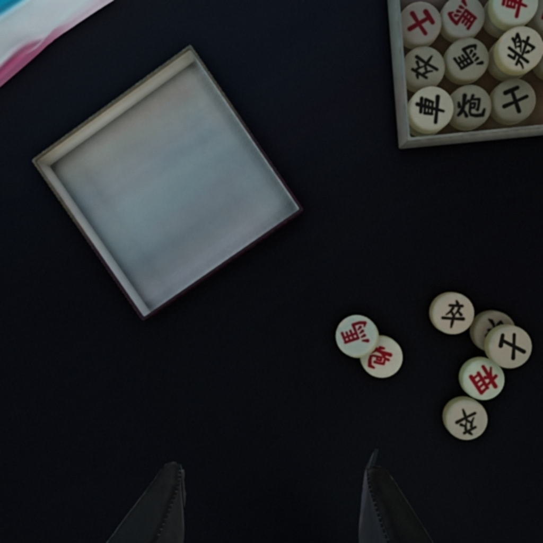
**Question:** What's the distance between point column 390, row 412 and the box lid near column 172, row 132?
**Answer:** About 0.234 m.

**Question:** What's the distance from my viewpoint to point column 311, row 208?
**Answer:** About 0.304 m.

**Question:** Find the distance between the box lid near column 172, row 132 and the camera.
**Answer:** About 0.303 m.

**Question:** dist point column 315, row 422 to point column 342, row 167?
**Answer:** About 0.170 m.

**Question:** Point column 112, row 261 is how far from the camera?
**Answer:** About 0.303 m.

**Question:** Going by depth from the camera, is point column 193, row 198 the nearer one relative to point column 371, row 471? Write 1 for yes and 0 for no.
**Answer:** 0

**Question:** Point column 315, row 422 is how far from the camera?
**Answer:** About 0.309 m.

